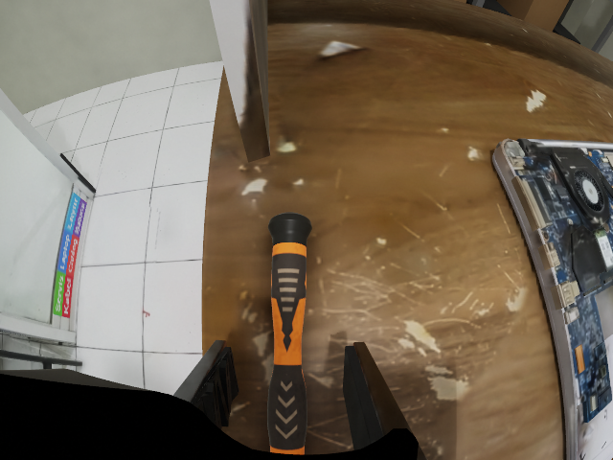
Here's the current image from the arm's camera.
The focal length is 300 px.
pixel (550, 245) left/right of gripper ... right
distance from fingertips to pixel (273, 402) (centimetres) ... 2
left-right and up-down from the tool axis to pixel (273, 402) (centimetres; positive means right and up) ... (-1, -2)
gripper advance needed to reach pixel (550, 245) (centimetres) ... 4
